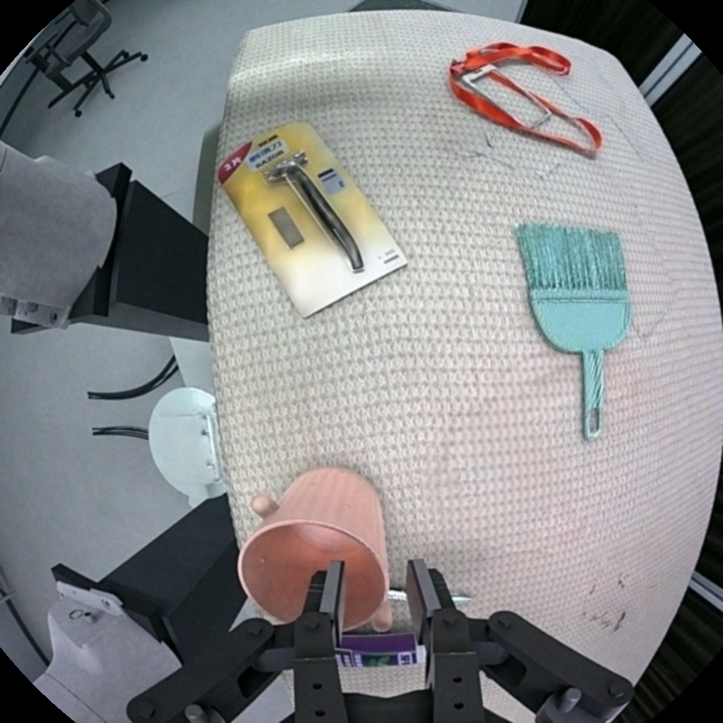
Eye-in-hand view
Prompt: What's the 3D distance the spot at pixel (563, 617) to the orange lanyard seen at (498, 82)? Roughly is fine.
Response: ~0.59 meters.

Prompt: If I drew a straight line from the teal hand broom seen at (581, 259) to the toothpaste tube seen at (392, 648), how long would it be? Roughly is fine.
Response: ~0.38 meters.

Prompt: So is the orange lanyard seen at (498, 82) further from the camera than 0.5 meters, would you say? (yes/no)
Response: No.

